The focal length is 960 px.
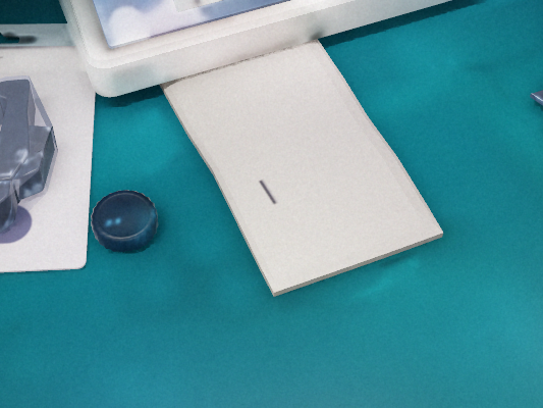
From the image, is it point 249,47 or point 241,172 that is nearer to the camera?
point 241,172

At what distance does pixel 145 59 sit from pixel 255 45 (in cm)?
6.4

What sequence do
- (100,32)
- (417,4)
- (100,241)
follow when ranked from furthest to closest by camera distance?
(417,4), (100,32), (100,241)

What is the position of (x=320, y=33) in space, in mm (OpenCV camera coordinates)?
(28, -97, 541)

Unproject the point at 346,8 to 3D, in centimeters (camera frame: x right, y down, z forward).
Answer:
(4.2, -10.9, 53.4)

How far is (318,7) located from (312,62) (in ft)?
0.101

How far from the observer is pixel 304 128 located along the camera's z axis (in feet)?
1.666

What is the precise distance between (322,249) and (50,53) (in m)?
0.200

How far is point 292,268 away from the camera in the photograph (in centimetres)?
45.9

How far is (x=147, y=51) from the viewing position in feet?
1.642

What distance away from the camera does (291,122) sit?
20.07 inches

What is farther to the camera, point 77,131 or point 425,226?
point 77,131

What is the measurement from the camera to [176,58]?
20.12 inches

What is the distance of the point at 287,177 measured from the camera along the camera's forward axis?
1.602 ft

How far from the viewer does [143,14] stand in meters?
0.503

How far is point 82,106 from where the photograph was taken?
52.1 cm

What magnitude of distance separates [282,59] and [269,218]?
10.9cm
